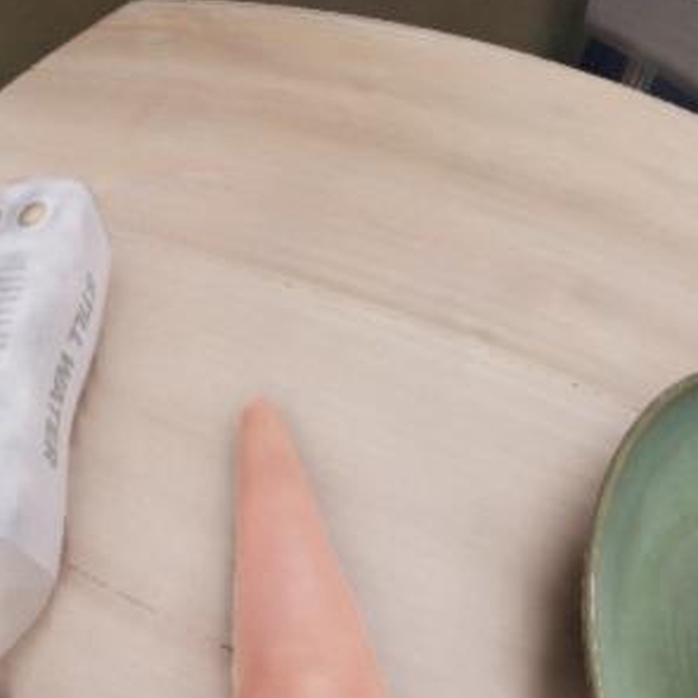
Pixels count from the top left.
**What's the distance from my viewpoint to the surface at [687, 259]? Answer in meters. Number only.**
0.299

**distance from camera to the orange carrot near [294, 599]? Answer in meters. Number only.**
0.154

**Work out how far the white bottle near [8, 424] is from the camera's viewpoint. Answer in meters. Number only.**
0.165

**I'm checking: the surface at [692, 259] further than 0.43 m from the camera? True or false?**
False.

